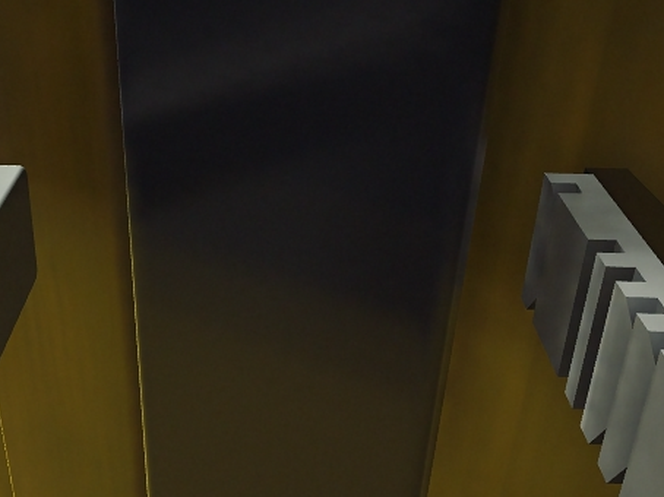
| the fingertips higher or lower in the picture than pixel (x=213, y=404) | higher |
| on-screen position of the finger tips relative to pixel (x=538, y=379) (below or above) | above |
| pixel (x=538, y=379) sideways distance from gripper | right by 3.2 cm |
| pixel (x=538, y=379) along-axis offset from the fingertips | 2.1 cm |
